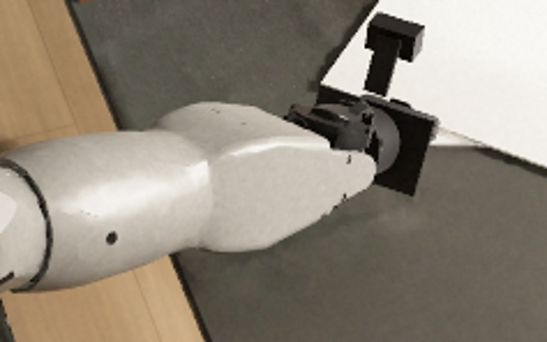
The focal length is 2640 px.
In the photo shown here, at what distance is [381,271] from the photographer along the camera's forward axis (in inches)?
86.67

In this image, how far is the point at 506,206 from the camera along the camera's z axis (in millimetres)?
2249

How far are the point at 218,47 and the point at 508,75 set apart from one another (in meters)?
0.264

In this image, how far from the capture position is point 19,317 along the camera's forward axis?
308.1 cm

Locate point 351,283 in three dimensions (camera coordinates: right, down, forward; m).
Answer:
(0.065, 0.093, 2.193)

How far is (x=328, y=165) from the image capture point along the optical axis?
1.992 meters

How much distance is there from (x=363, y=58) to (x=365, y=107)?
29.4 cm

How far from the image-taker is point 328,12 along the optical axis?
2.411 metres

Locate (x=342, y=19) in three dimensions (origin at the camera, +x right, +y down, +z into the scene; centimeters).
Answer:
(6.3, -13.8, 240.5)

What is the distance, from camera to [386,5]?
2.406 meters

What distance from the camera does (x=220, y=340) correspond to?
215.3 centimetres

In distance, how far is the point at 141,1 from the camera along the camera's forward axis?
2.422 meters

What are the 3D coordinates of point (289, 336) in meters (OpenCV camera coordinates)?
(0.013, 0.135, 2.156)

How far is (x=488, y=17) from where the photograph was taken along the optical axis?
7.856 feet
